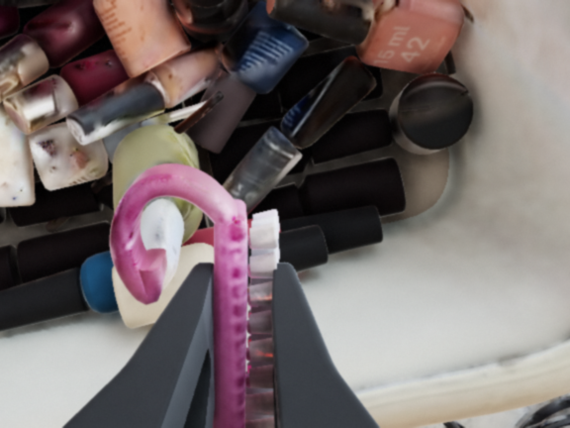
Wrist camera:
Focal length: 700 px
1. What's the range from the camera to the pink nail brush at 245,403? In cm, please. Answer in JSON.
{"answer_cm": 12}
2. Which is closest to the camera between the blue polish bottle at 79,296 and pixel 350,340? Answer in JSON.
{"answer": "pixel 350,340"}
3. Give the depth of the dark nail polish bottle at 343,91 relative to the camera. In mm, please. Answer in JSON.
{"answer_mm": 269}
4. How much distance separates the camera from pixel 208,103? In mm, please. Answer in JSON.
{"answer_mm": 255}
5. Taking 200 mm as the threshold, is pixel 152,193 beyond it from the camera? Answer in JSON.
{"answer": false}
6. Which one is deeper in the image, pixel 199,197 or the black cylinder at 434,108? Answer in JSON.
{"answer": "black cylinder at 434,108"}
